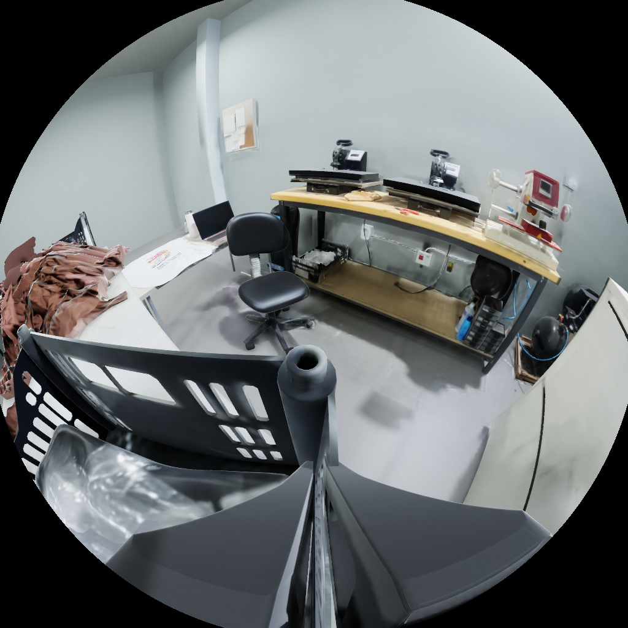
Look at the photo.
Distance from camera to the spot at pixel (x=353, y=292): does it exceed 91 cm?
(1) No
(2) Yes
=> (2) Yes
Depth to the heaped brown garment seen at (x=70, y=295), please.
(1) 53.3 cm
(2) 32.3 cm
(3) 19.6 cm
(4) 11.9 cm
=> (2) 32.3 cm
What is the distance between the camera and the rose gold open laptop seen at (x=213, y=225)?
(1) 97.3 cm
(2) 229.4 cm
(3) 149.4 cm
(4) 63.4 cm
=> (3) 149.4 cm
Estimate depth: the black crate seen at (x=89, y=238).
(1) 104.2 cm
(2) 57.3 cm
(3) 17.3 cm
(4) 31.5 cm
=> (2) 57.3 cm
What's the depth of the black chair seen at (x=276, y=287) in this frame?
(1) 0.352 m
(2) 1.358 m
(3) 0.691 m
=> (2) 1.358 m
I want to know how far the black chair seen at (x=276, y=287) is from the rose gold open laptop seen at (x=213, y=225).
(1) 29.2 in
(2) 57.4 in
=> (1) 29.2 in
